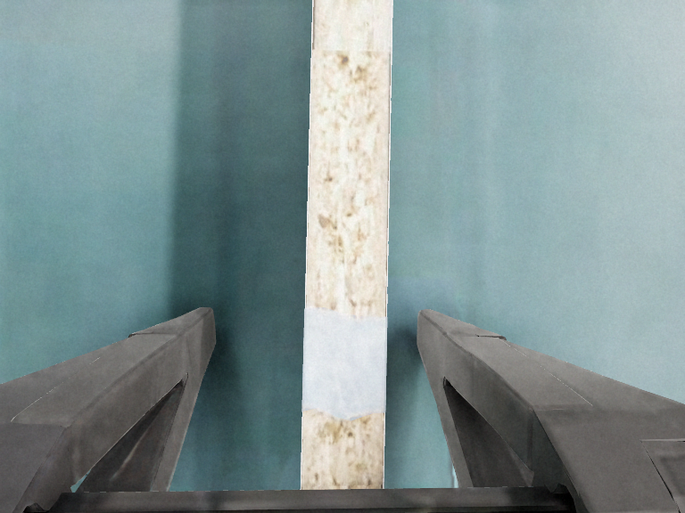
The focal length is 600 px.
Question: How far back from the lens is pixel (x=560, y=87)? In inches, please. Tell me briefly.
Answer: Looks like 6.9 in.

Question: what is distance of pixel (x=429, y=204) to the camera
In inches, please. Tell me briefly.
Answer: Close to 6.8 in.

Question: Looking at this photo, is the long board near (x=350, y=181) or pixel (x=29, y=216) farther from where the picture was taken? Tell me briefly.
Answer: Pixel (x=29, y=216), I'd say.

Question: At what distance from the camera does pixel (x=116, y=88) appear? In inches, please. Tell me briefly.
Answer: Depth: 6.8 in.

